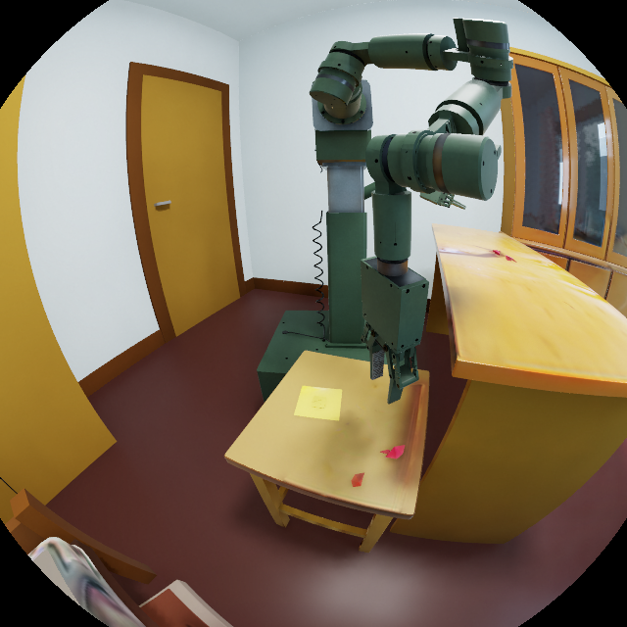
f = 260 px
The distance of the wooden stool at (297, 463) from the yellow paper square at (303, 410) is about 5.4 inches.
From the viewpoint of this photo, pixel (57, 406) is 24.8 inches away.
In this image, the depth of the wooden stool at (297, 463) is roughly 16.7 inches.
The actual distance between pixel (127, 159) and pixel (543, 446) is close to 85.8 inches.
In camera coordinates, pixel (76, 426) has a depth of 27.8 inches.
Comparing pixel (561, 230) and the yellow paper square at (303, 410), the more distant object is pixel (561, 230).
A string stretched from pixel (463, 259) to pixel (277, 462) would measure 27.2 inches.
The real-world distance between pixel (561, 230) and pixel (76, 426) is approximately 110.5 inches.
